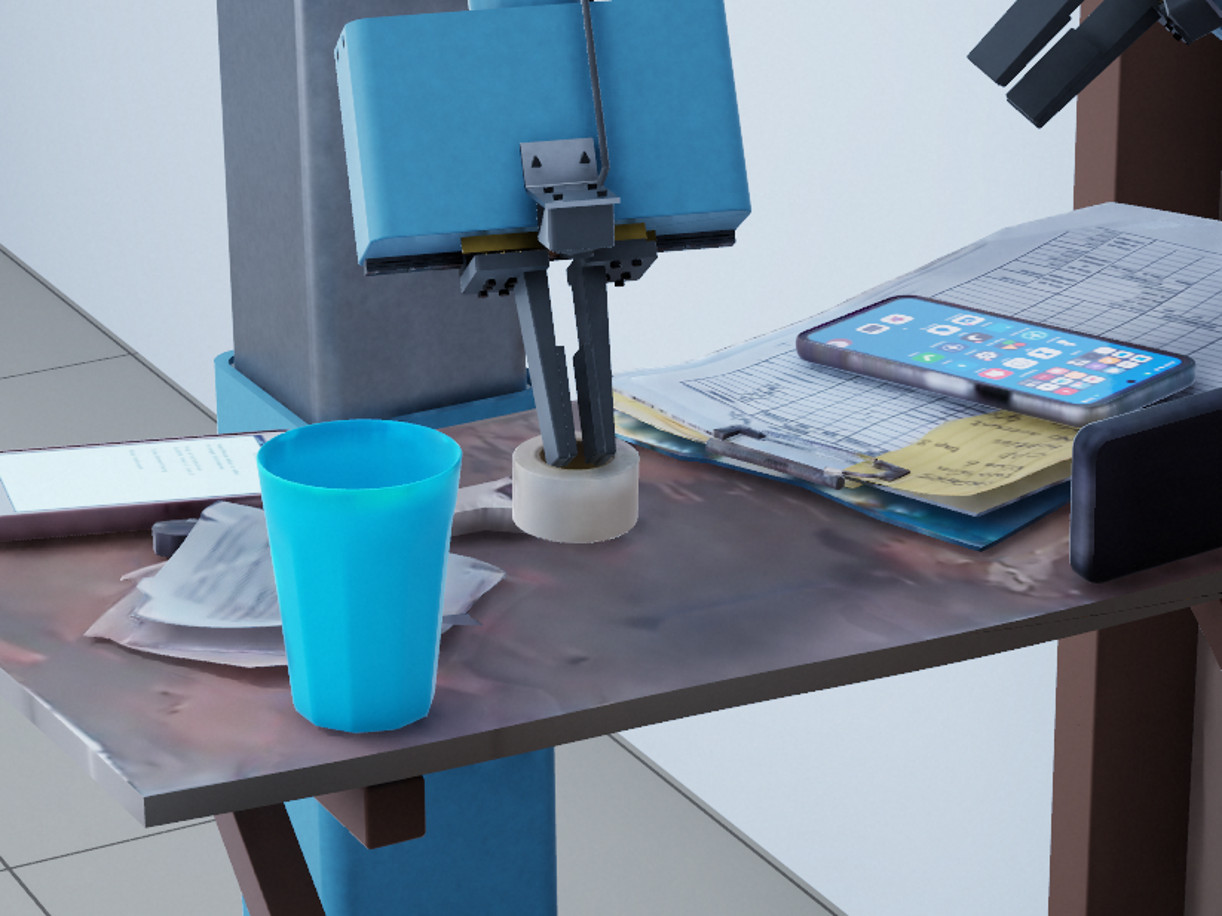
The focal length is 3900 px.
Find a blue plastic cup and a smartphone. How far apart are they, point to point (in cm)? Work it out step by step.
Blue plastic cup: pixel (342, 604), depth ≈ 137.0 cm
Smartphone: pixel (974, 360), depth ≈ 167.4 cm
Difference across the image ≈ 29.3 cm
Depth difference = 167.4 - 137.0 = 30.4 cm
Straight-line distance = √(difference across the image² + depth difference²) = √(29.3² + 30.4²) = 42.2 cm
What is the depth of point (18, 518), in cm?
156.4
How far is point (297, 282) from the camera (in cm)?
199.8
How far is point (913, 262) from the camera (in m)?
2.961
